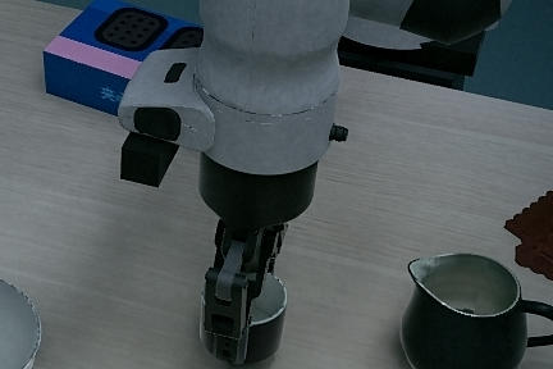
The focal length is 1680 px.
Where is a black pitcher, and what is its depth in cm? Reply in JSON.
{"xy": [461, 354], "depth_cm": 112.3}
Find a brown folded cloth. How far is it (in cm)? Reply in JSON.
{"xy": [528, 227], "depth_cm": 128.9}
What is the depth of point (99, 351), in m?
1.18
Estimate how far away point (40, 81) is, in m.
1.42
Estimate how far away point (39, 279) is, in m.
1.24
